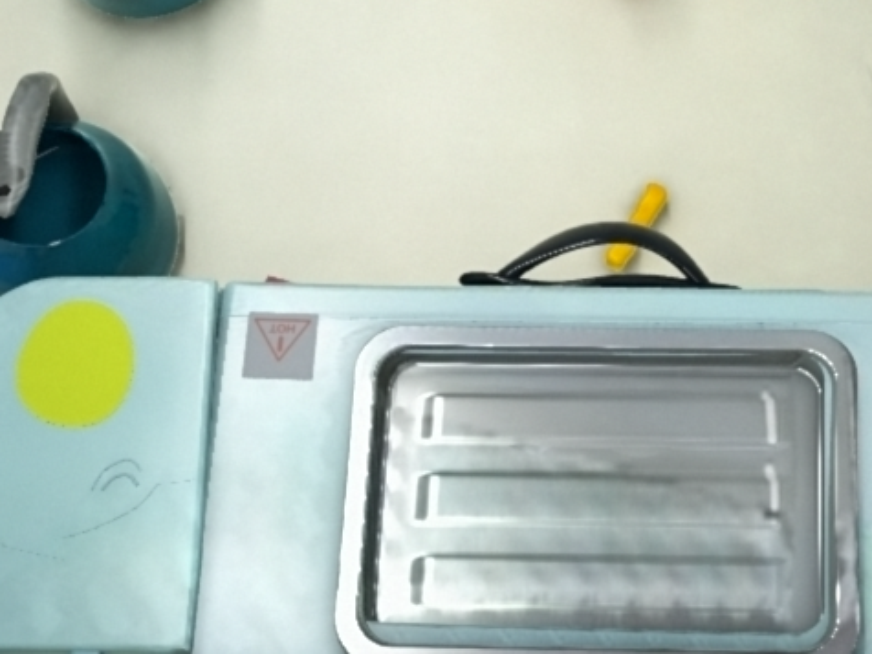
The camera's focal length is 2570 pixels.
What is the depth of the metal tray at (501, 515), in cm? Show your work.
Actual span ≈ 23.0 cm
Edge pixels: (344, 490), (856, 490)
Span in pixels = 856 - 344 = 512 px
Distance from the camera = focal length * actual span / span in pixels = 2570 * 23.0 / 512 = 115.4 cm
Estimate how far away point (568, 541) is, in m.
1.152
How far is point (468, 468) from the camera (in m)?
1.171
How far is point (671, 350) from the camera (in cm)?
118.4
